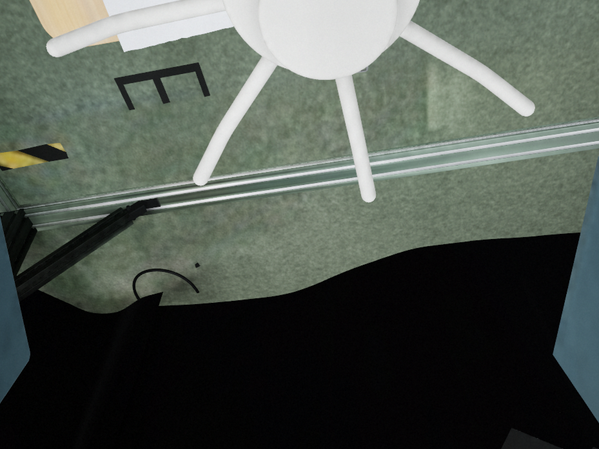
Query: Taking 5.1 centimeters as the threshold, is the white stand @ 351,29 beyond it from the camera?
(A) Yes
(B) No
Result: (A) Yes
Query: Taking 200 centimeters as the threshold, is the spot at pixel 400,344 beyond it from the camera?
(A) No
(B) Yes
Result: (A) No
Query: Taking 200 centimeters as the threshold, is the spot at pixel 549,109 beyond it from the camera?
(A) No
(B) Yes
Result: (A) No
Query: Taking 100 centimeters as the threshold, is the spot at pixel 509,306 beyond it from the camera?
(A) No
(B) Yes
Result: (B) Yes
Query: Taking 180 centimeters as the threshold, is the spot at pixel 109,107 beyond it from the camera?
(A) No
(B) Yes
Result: (A) No
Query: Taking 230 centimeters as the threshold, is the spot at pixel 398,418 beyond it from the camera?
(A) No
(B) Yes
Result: (A) No
